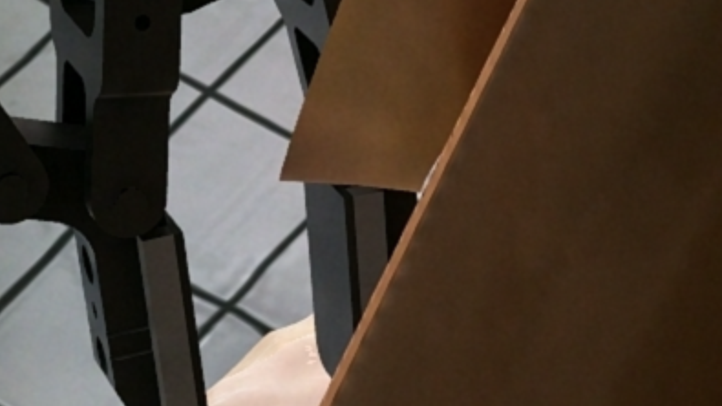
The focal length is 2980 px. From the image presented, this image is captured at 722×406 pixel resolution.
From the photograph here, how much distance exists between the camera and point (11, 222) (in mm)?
455

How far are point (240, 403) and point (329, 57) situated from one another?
9.85 inches

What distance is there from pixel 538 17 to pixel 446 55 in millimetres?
24

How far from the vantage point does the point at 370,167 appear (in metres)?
0.318

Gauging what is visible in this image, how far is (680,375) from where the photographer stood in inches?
18.00

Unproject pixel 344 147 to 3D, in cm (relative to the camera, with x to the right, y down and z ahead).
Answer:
(-0.2, -0.6, 31.4)

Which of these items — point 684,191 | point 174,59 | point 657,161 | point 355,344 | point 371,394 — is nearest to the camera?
point 355,344

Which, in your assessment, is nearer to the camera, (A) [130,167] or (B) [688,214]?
(B) [688,214]

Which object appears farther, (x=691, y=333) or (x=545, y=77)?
(x=691, y=333)

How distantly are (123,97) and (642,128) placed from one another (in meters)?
0.106

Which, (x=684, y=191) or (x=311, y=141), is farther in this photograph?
(x=684, y=191)

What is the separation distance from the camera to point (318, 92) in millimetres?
305

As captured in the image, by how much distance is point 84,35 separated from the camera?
45.5 cm

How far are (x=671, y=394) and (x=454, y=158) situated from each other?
0.203 meters

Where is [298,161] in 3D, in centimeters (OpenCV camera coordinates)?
(-0.7, -0.4, 31.6)

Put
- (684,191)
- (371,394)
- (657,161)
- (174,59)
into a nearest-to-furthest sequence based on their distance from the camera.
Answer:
(371,394) → (657,161) → (684,191) → (174,59)

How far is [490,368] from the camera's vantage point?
0.335 metres

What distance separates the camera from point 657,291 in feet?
1.397

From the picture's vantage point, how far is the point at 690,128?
1.330 ft

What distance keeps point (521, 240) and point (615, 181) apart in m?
0.048

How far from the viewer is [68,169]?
460 millimetres

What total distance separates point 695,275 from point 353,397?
198 millimetres

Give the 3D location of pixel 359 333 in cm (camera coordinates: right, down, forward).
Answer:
(0.0, 1.1, 24.6)
